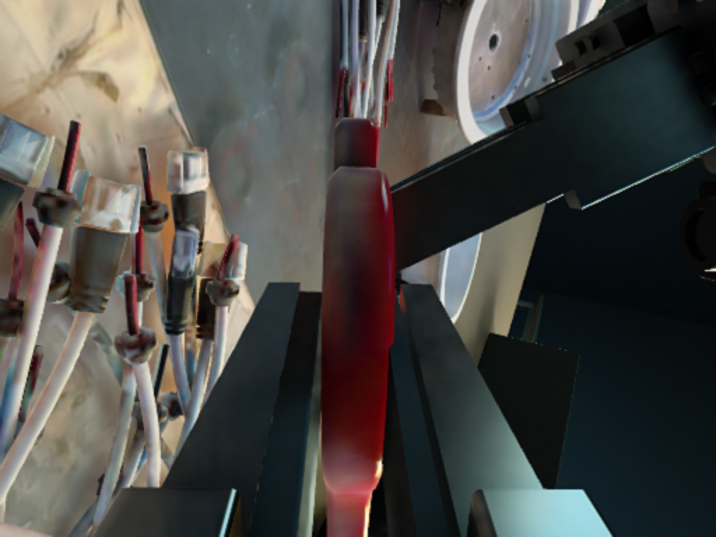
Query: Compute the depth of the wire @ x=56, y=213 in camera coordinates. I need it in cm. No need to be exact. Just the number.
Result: 12
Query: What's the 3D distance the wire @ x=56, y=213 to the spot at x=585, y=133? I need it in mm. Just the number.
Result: 112
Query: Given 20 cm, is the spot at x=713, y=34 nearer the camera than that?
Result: Yes.
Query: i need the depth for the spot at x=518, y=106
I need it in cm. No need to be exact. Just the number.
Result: 13
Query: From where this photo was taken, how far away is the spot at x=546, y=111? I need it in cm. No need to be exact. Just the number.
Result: 11
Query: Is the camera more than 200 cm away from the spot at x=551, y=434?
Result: No.
